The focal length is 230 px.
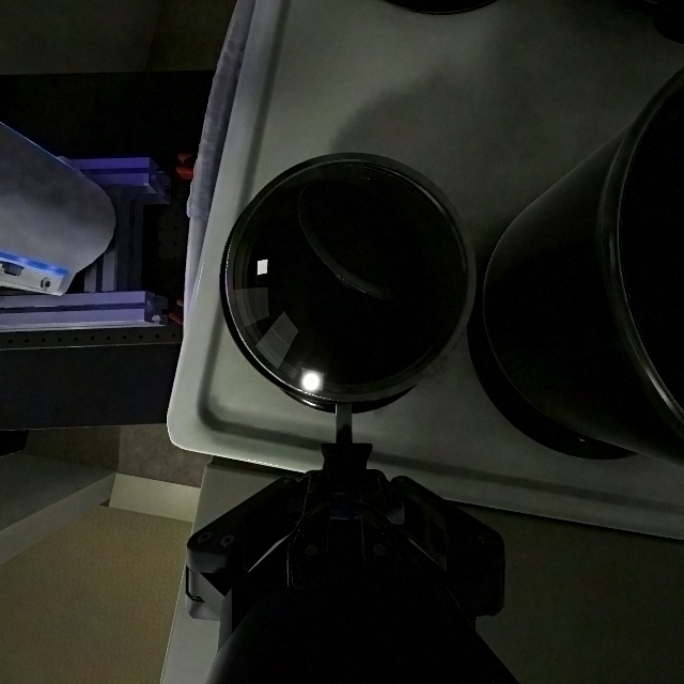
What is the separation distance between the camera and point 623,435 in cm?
13.3

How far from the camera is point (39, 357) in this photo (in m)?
0.378

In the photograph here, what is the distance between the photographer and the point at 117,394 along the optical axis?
37.5cm

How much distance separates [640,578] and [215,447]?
39.0 centimetres

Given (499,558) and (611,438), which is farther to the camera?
(611,438)

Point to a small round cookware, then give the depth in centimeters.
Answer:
(336, 311), 12.5 centimeters

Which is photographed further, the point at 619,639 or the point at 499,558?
the point at 619,639

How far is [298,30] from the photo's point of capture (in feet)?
0.792

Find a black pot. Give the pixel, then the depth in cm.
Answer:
[569,323], 12.4 cm

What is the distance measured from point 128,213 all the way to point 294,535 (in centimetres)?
49.3

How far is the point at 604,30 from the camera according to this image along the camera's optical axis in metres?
0.243

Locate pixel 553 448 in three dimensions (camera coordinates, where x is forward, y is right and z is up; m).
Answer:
(0.212, 0.192, -0.097)

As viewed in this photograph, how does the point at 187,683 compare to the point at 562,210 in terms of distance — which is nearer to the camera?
the point at 562,210

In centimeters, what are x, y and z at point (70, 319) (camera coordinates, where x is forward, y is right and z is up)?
(32.6, -38.0, 3.2)

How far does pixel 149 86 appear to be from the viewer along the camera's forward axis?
421 millimetres

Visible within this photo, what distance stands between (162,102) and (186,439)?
587 millimetres

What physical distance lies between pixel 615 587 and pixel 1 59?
1871 millimetres

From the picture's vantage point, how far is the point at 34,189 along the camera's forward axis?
0.803ft

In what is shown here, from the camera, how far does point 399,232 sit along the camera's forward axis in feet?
0.310
